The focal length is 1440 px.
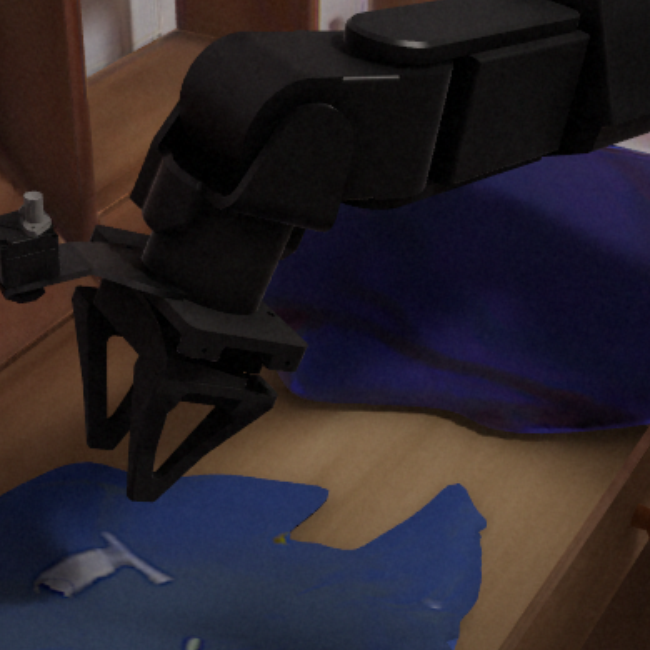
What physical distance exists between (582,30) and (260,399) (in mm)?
254

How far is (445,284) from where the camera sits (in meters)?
0.905

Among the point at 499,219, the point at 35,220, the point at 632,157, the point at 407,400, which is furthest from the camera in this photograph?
the point at 632,157

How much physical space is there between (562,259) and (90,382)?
368mm

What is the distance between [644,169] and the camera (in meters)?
1.014

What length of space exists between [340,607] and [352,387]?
18.0cm

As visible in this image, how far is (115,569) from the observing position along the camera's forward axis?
28.82 inches

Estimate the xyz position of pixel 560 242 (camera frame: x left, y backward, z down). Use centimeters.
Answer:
(-15.2, -93.9, -5.3)

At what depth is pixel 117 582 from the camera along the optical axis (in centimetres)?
72.2

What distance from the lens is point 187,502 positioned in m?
0.798

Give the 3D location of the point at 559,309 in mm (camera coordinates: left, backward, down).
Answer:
(-142, -886, -9)

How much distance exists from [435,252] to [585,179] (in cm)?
14.0

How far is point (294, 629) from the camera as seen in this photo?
71.3 centimetres

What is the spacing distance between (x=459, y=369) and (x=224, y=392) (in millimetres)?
273

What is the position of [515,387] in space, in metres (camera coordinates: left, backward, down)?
(-0.113, -0.856, 0.037)

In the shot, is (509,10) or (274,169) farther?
(509,10)

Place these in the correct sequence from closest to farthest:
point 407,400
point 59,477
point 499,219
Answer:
point 59,477 < point 407,400 < point 499,219

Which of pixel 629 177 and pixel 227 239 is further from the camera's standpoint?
pixel 629 177

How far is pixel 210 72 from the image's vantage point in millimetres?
615

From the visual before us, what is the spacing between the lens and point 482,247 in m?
0.933

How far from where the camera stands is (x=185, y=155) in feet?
2.091

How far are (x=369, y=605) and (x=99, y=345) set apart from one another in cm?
19.5

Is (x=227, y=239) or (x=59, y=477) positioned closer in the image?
(x=227, y=239)
